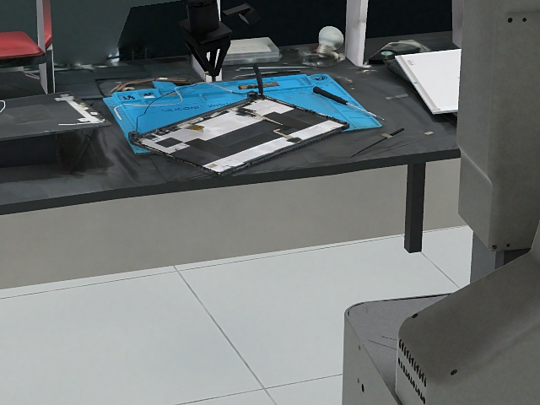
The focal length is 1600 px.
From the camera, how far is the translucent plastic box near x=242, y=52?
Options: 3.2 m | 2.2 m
3.2 m
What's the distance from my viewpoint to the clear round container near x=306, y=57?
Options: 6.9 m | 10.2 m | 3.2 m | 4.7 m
3.2 m
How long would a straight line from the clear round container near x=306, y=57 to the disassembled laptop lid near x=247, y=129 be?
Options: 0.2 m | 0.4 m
0.4 m
